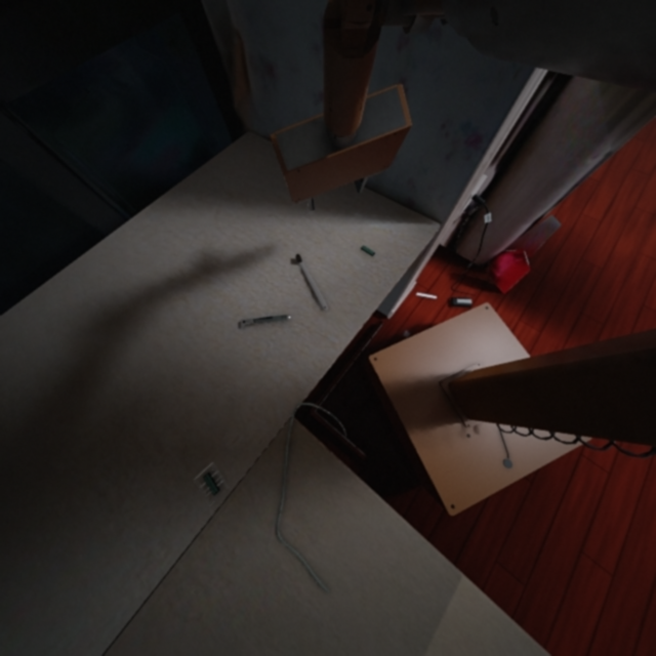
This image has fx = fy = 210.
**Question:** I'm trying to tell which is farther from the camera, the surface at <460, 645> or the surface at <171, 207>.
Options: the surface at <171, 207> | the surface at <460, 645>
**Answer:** the surface at <171, 207>

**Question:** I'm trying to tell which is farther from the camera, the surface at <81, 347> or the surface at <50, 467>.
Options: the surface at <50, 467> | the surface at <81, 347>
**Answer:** the surface at <81, 347>

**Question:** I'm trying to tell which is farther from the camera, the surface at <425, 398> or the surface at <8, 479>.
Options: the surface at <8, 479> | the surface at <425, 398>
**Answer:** the surface at <425, 398>

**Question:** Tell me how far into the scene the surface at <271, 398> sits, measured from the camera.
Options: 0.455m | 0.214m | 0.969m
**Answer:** 0.455m

